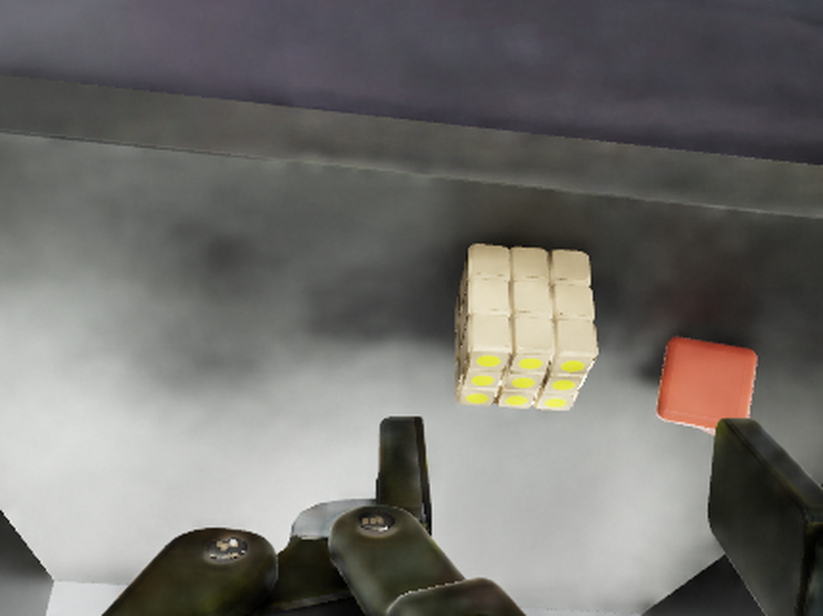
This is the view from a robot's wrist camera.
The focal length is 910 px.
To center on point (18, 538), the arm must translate left.
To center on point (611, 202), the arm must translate right.
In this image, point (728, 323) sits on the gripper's right.
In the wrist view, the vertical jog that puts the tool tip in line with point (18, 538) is 6 inches down.
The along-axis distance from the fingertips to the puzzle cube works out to 2 inches.
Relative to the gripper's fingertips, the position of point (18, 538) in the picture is lower.
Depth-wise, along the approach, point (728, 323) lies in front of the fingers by 4 inches.
